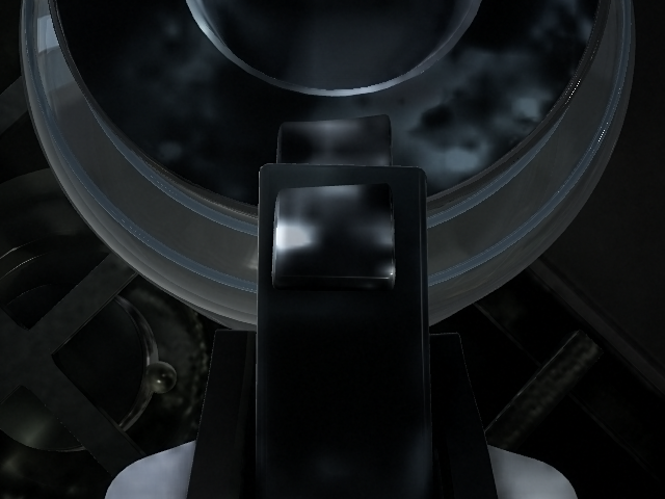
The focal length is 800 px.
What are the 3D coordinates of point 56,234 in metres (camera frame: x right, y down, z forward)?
(-0.100, -0.005, 0.290)

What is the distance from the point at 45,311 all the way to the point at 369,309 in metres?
0.184

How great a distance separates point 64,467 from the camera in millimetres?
281

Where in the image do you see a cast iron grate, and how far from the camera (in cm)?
[521, 413], 23.8 cm

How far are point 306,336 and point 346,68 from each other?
0.051 m

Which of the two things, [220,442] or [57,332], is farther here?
[57,332]

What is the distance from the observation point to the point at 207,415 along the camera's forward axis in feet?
0.390

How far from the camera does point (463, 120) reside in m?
0.128

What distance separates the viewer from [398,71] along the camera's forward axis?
140 mm

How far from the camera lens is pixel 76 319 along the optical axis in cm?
24.2

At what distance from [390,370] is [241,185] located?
37 mm

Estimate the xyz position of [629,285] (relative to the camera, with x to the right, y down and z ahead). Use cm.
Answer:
(9.3, 1.1, 24.8)

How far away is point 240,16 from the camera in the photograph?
0.465 ft

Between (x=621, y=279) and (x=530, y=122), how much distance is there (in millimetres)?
136

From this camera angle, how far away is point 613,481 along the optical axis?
284mm

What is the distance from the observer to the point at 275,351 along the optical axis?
117 mm

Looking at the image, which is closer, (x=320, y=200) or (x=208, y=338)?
(x=320, y=200)

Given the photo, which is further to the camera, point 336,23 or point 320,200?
point 336,23
